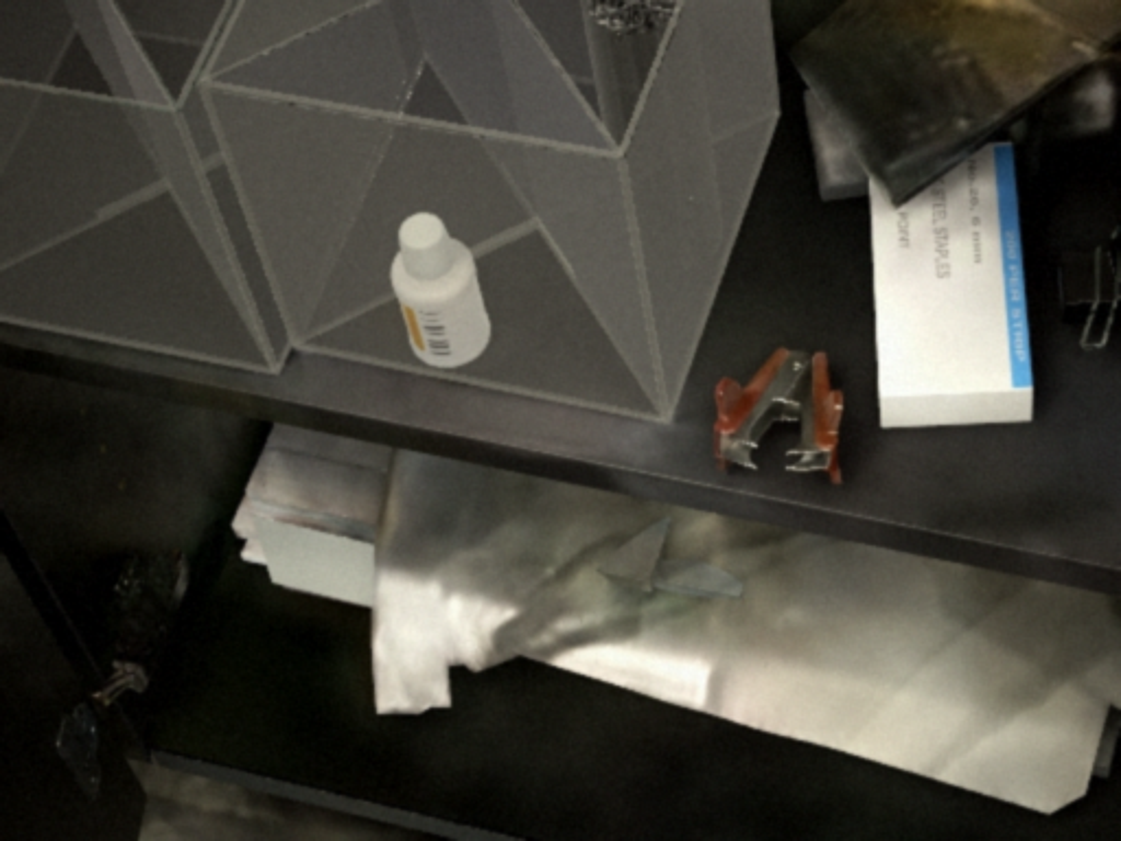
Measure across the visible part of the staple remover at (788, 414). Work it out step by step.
True size ≈ 4.3 cm
Endpoints: (718, 411), (840, 417)
Size in pixels = √((840 - 718)² + (417 - 411)²) = 122 px
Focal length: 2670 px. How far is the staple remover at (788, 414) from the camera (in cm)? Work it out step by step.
Depth = focal length × true size / size in pixels = 2670 × 4.3 / 122 = 94.1 cm
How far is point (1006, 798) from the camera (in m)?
1.237
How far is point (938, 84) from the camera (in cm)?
98.6
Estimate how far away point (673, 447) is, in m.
0.966
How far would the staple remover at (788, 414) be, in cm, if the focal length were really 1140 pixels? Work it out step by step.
Depth = focal length × true size / size in pixels = 1140 × 4.3 / 122 = 40.2 cm
